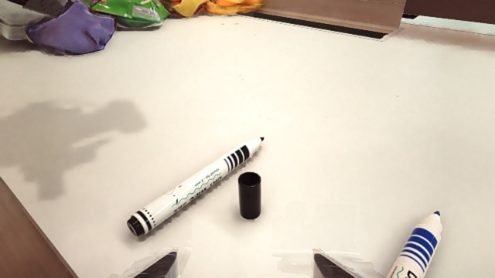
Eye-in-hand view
Question: Please report the distance between the fingertips and point (35, 187). Round it. Spell it out.
Answer: twenty-three centimetres

Question: Please report the distance between the fingertips and the blue marker seen at (418, 255). Round it. Spell it out.
Answer: thirteen centimetres

Question: Please report the distance between the fingertips and point (465, 164). Round it. Spell it out.
Answer: twenty-five centimetres

Question: Please report the distance between the fingertips and point (80, 274). Round it. Spell it out.
Answer: fourteen centimetres

